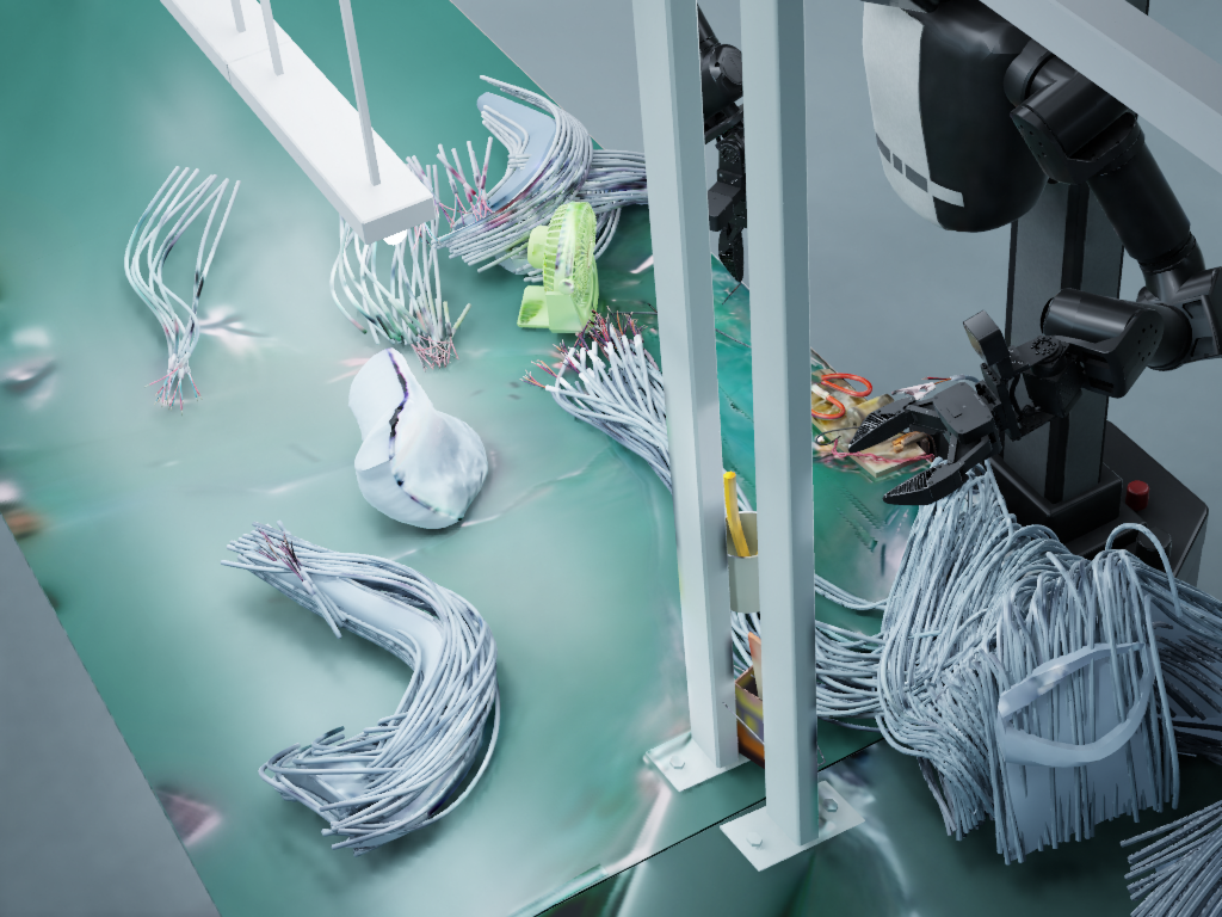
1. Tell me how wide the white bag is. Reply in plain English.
Best guess: 0.7 feet.
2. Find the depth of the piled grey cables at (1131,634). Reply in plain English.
I'd say 8.3 feet.
